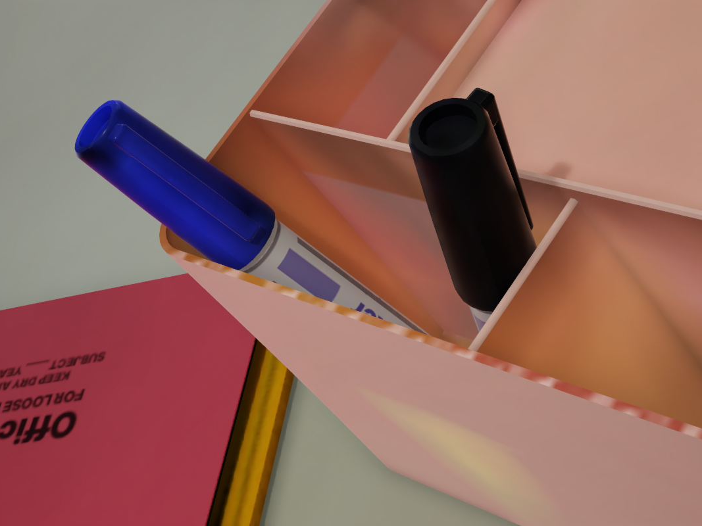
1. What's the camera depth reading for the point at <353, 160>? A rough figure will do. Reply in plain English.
It's 0.38 m away.
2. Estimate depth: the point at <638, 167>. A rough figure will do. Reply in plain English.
Approximately 0.32 m.
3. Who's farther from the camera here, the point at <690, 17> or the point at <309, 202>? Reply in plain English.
The point at <309, 202>, I'd say.
